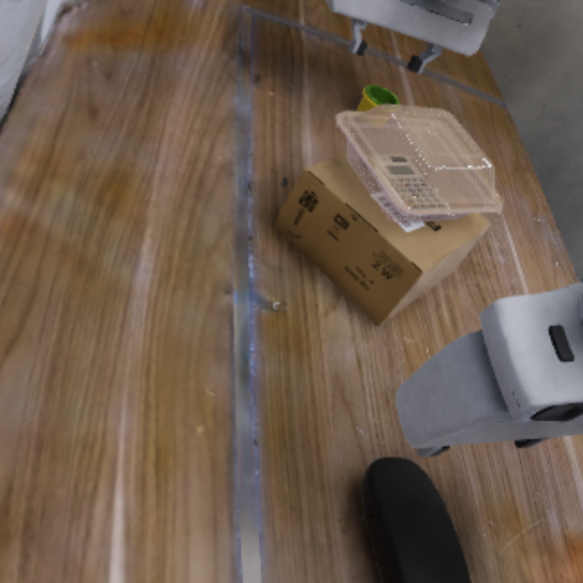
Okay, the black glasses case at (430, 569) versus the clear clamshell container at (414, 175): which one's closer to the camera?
Comparing the black glasses case at (430, 569) and the clear clamshell container at (414, 175), the smaller distance from the camera belongs to the black glasses case.
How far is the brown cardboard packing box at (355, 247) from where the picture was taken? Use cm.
The camera is separated from the brown cardboard packing box at (355, 247) by 65.6 cm.
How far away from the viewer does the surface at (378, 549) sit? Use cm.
The distance between the lens and the surface at (378, 549) is 50.0 cm.
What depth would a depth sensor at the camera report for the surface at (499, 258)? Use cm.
From where the picture was taken, the surface at (499, 258) is about 84.5 cm away.
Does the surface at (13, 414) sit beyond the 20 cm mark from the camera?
Yes
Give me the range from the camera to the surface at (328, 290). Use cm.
The surface at (328, 290) sits 68.8 cm from the camera.
